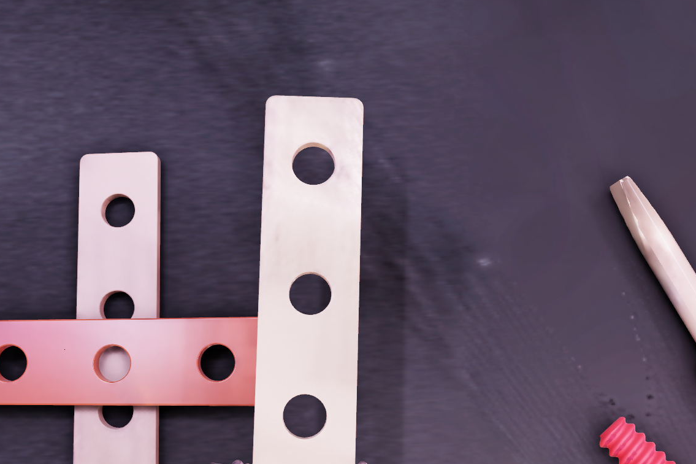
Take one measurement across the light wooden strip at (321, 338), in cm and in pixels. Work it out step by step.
Actual size ≈ 2.8 cm
Opposite edges: (257, 337), (358, 340)
Size in the image = √((358 - 257)² + (340 - 337)²) = 101 px
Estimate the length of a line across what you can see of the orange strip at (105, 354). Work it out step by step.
Actual size ≈ 3.0 cm
Opposite edges: (105, 318), (105, 405)
Size in the image = 405 - 318 = 87 px
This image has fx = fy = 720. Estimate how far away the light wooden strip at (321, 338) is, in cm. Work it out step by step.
Depth = focal length · actual size / size in the image = 720 · 2.8 / 101 = 20.0 cm
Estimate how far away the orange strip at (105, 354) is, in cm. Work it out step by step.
Depth = focal length · actual size / size in the image = 720 · 3.0 / 87 = 24.8 cm
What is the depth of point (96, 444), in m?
0.252
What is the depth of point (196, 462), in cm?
25.7
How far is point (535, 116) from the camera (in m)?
0.269
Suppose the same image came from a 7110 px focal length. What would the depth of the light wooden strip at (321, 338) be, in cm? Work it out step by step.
Depth = focal length · actual size / size in the image = 7110 · 2.8 / 101 = 197.1 cm
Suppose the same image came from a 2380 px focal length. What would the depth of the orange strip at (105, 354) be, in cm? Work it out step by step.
Depth = focal length · actual size / size in the image = 2380 · 3.0 / 87 = 82.1 cm
